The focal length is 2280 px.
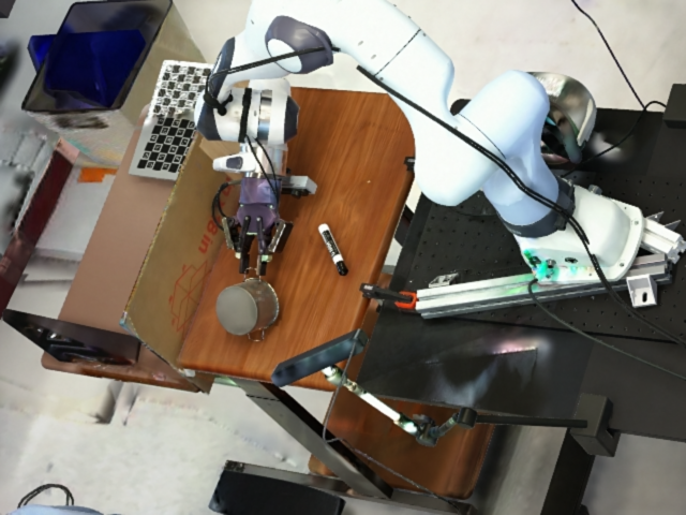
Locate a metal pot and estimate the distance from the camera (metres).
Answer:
(254, 311), 4.089 metres

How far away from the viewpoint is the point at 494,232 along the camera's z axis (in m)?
4.055

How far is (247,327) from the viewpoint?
13.464ft

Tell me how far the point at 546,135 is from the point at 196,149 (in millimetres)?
672

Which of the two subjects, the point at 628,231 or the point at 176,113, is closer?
the point at 628,231

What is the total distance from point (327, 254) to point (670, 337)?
0.731 m

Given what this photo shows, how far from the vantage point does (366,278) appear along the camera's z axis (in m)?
4.126

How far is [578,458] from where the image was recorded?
4.594 metres

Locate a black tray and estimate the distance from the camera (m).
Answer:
(114,356), 4.451 m

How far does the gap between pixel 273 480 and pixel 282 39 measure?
33.25 inches

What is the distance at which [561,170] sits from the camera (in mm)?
4054

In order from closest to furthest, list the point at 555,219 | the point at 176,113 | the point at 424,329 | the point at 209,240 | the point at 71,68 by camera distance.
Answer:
the point at 555,219, the point at 424,329, the point at 209,240, the point at 176,113, the point at 71,68

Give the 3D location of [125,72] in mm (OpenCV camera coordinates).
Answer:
(-513, -437, 5393)

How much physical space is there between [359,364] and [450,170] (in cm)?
135.4

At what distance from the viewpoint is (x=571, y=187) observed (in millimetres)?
3799

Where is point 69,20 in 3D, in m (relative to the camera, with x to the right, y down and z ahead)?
(-0.666, -0.575, 5.557)

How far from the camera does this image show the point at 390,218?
4167mm

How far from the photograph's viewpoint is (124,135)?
545.5 cm

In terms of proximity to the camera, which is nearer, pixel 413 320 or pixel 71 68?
pixel 413 320
